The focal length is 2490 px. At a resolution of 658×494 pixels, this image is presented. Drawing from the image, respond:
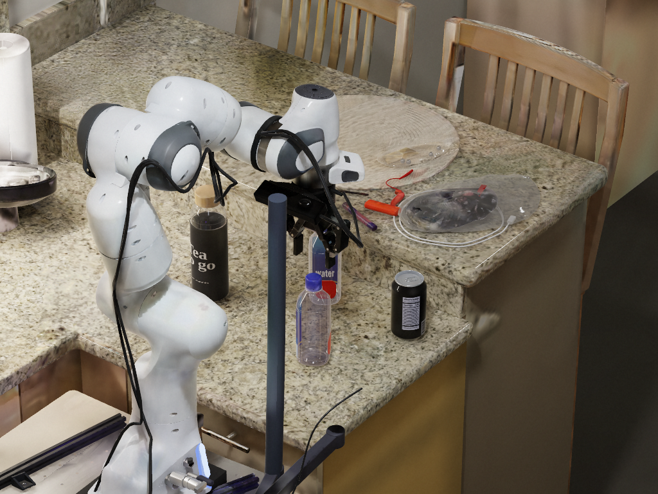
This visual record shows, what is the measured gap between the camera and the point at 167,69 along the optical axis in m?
5.325

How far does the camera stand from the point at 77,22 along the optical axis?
5408 mm

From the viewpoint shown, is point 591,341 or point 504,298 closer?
point 504,298

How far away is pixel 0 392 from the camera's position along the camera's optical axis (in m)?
4.562

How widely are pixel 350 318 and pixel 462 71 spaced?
875 millimetres

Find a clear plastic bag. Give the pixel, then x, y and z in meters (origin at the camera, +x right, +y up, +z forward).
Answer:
(447, 200), at (0.228, 0.090, 4.797)

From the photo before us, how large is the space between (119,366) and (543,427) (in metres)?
1.006

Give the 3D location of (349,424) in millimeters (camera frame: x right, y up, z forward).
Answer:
(37, -317, 4453)

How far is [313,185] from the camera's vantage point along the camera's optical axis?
4.360 metres

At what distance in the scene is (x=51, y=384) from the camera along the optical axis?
4720mm

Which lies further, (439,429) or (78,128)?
(439,429)

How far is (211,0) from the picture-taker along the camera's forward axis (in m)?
5.807

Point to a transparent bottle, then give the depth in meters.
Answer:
(307, 341), 4.556 meters

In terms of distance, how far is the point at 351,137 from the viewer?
506.9cm

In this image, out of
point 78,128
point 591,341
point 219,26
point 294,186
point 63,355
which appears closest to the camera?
point 78,128

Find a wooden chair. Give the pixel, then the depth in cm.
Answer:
[456, 39], 533.6 cm

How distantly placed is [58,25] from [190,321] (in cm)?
147.6

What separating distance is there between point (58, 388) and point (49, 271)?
25.6 cm

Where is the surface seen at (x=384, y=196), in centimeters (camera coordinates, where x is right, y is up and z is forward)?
(10.9, 9.9, 488.1)

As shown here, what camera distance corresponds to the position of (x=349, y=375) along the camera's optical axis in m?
4.568

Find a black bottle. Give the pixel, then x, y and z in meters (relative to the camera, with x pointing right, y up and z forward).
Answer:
(207,225), at (-0.229, 0.040, 4.678)
